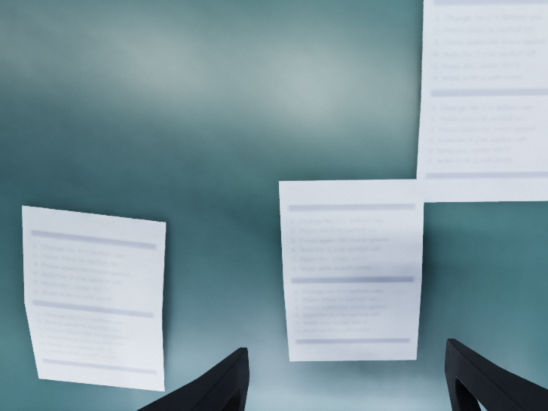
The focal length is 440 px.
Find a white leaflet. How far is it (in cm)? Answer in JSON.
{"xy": [86, 308], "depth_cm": 18.7}
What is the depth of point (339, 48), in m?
0.160
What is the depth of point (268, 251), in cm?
18.4
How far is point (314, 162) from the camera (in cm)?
17.3
